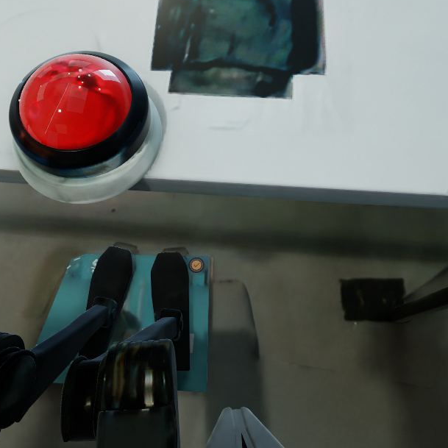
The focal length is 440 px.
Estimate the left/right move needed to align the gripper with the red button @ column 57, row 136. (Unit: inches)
4.3 inches left

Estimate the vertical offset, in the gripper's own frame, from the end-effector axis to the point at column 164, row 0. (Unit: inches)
2.4 inches up

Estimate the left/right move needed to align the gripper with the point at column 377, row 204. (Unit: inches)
5.1 inches right

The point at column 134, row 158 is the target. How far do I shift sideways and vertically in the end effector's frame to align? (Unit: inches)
2.5 inches left and 1.3 inches down

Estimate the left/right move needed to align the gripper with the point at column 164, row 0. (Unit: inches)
1.9 inches left

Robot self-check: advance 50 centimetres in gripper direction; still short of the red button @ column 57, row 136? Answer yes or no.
no

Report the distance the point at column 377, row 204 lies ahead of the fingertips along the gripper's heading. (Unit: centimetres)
24.9 centimetres

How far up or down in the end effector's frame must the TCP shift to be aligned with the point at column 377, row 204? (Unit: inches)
3.1 inches down

